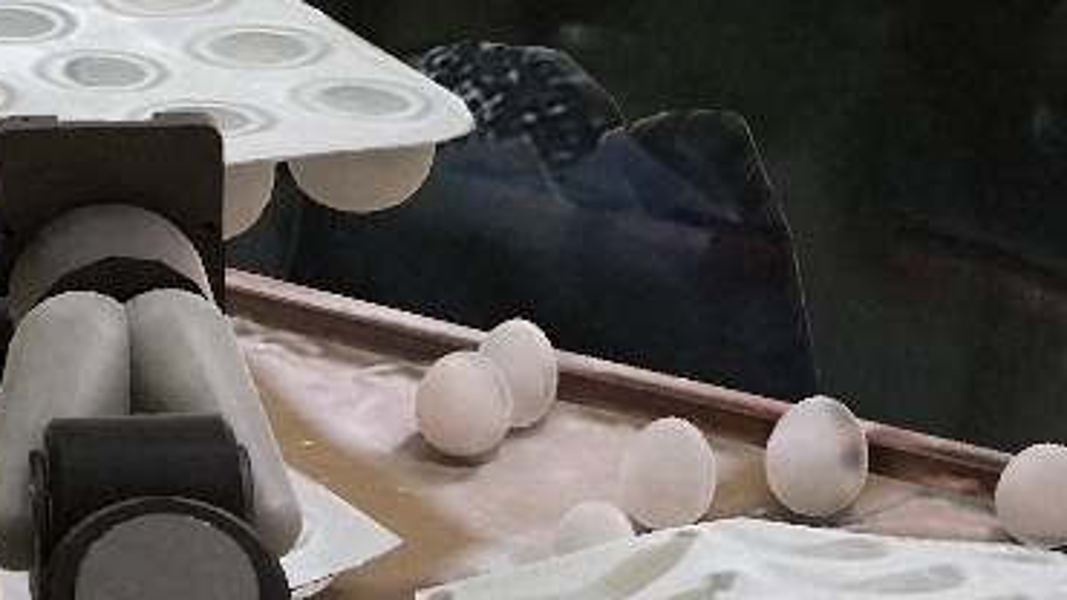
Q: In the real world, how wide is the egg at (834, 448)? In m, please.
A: 0.04 m
